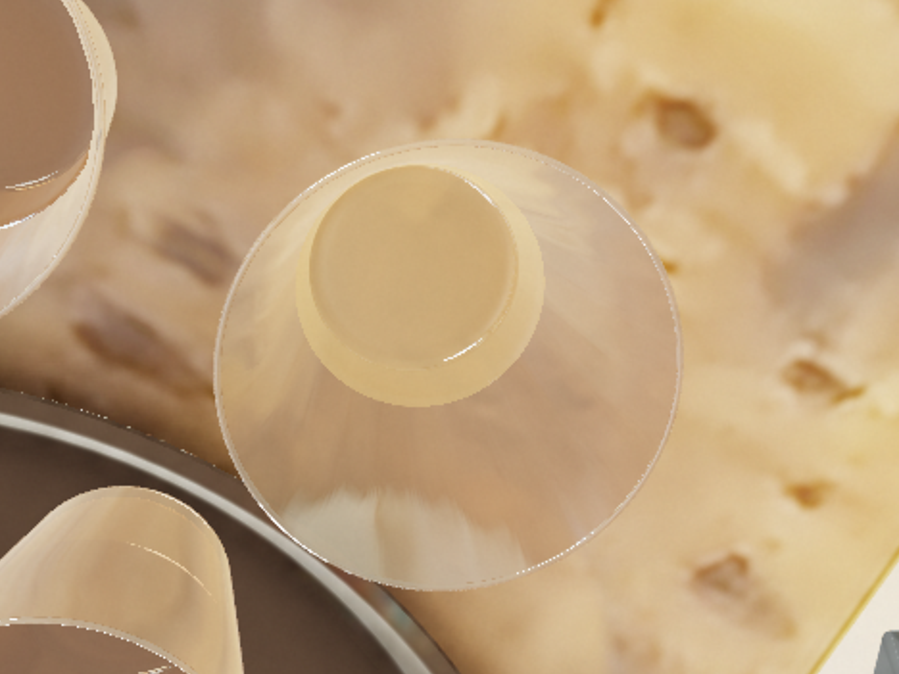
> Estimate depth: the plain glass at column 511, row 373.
Approx. 0.242 m.
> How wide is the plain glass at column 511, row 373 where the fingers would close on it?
Approx. 0.078 m.
